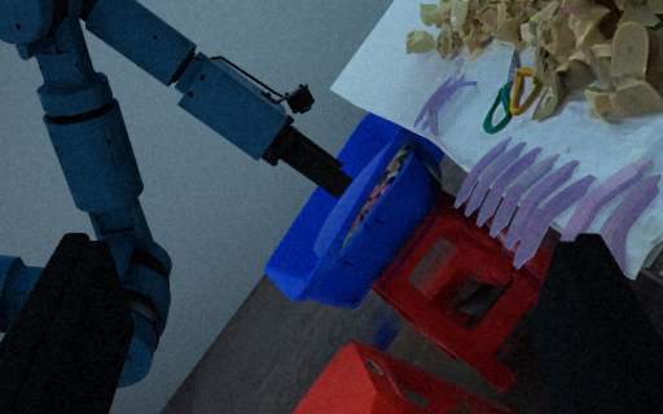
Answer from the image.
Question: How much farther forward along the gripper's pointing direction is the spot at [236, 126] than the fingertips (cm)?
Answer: Approx. 37.4 cm.

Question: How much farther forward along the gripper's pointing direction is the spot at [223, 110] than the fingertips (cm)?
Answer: Approx. 37.9 cm.

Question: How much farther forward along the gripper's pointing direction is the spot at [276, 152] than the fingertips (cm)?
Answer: Approx. 37.1 cm.

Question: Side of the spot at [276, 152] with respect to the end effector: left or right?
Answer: Left.

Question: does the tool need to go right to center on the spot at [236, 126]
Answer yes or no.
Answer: No.

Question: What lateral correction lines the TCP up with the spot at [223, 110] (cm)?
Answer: 9.2 cm left.

